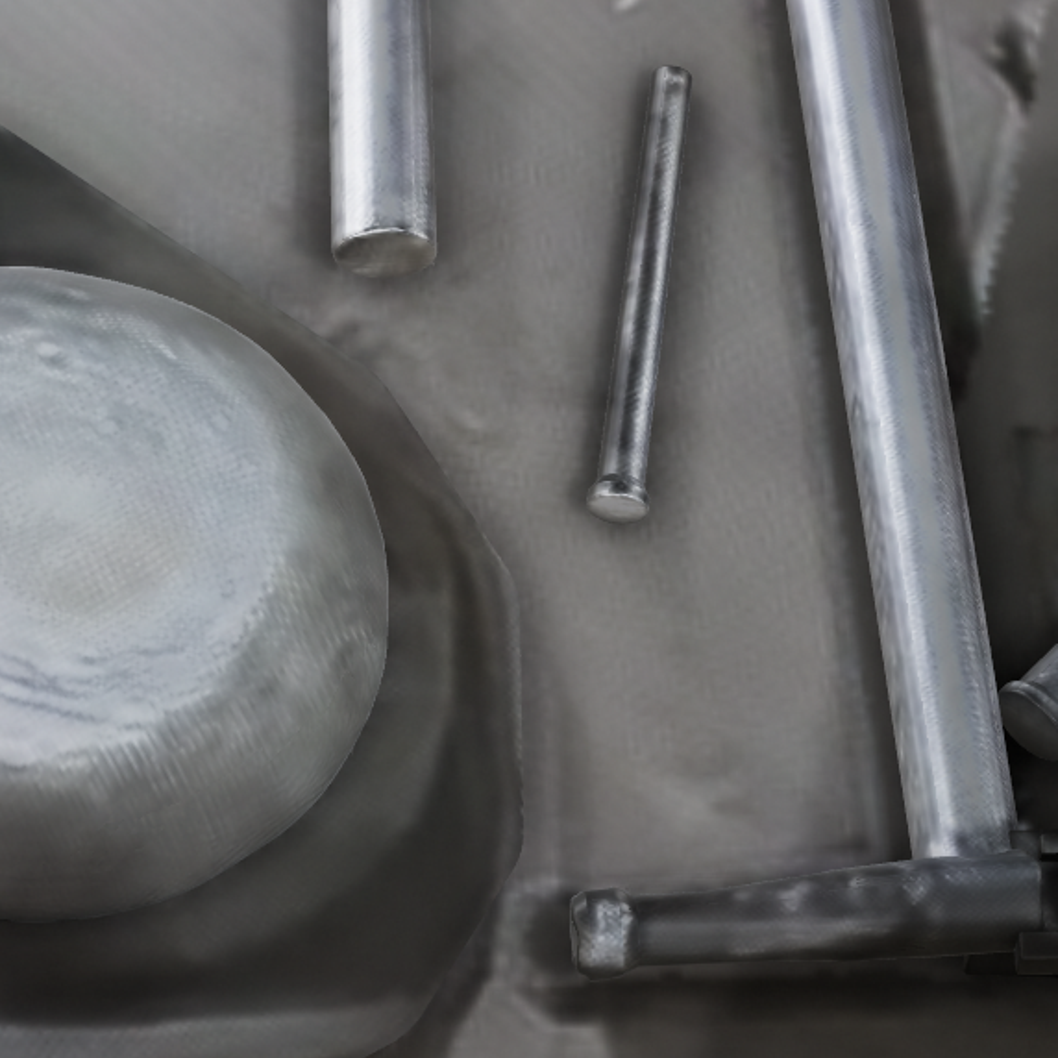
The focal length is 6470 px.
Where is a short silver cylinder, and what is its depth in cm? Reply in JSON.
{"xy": [391, 111], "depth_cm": 159.4}
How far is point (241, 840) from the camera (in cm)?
148.5
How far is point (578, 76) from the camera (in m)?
1.632
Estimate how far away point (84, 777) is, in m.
1.469
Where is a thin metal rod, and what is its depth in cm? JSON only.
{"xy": [648, 276], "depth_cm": 158.9}
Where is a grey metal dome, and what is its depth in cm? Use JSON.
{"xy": [182, 657], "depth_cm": 147.8}
